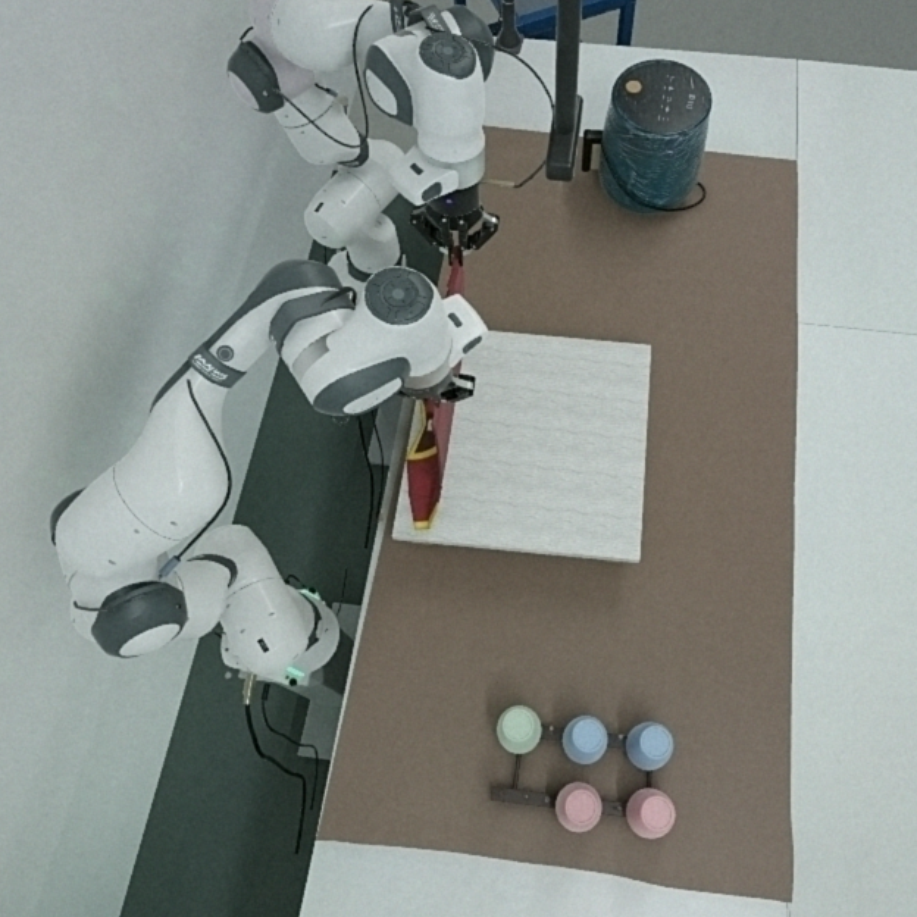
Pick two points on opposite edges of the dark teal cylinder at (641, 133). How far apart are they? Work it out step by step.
Actual span ≈ 22.2 cm
Edge pixels: (604, 126), (705, 147)
Span in the image = √((705 − 604)² + (147 − 126)²) = 103 px
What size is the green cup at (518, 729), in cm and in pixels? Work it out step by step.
Actual span ≈ 7.3 cm
Edge pixels: (496, 729), (540, 729)
Span in the image = 540 − 496 = 44 px
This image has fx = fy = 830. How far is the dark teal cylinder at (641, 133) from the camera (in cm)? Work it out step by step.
Depth = focal length × actual span / span in the image = 830 × 22.2 / 103 = 178.9 cm
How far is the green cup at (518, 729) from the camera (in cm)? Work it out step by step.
Depth = focal length × actual span / span in the image = 830 × 7.3 / 44 = 137.7 cm
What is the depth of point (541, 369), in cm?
164.7
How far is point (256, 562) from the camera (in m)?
1.297
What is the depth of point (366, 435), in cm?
251.6
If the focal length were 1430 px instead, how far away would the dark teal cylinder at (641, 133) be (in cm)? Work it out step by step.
Depth = focal length × actual span / span in the image = 1430 × 22.2 / 103 = 308.2 cm
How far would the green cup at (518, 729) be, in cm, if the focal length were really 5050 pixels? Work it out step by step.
Depth = focal length × actual span / span in the image = 5050 × 7.3 / 44 = 837.8 cm
